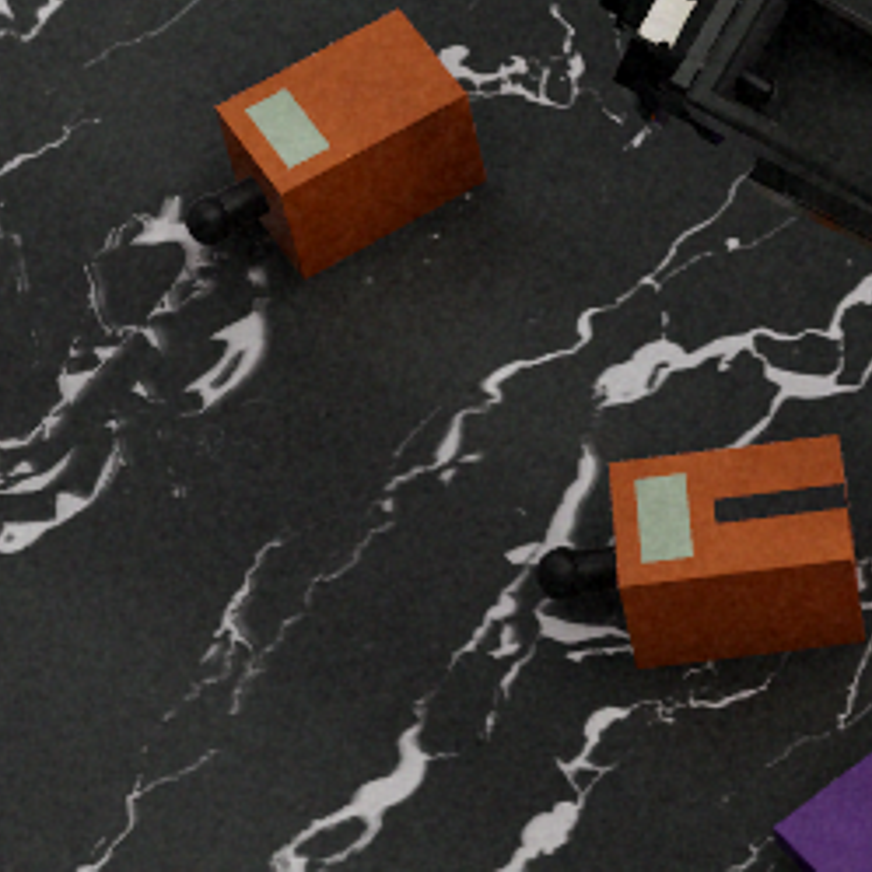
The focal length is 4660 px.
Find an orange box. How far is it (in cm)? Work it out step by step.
Location: (737, 520)
Edge pixels: (535, 577), (850, 538)
Span in pixels = √((850 - 535)² + (577 - 538)²) = 317 px
Real span ≈ 6.5 cm
Depth = focal length × real span / span in pixels = 4660 × 6.5 / 317 = 95.6 cm
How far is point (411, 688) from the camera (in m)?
0.94
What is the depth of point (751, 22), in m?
0.70
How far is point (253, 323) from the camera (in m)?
1.00
